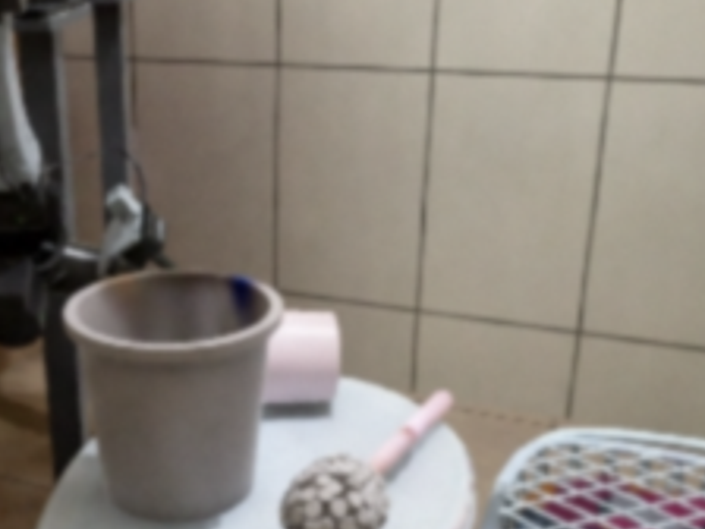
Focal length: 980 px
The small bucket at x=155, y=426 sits 0.77 m from the camera.
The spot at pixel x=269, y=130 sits 1.92 m from the camera.
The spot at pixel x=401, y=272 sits 1.93 m from the camera.
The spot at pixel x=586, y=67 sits 1.73 m from the camera.
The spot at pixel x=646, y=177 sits 1.76 m from the camera.
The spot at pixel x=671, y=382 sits 1.85 m from the camera.
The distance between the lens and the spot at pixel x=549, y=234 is 1.83 m.
